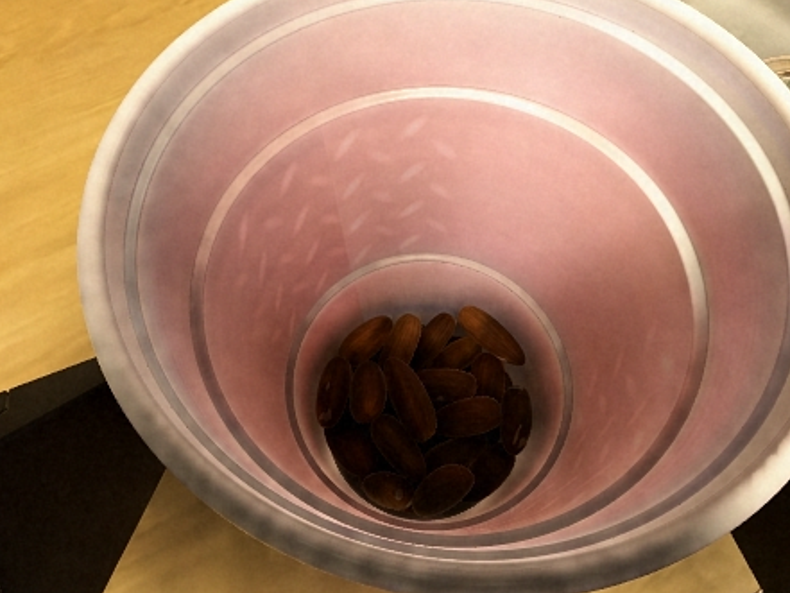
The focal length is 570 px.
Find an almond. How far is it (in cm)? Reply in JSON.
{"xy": [409, 400], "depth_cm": 15.1}
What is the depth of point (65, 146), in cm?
23.7
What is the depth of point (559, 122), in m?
0.112
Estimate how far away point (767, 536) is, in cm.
7.9
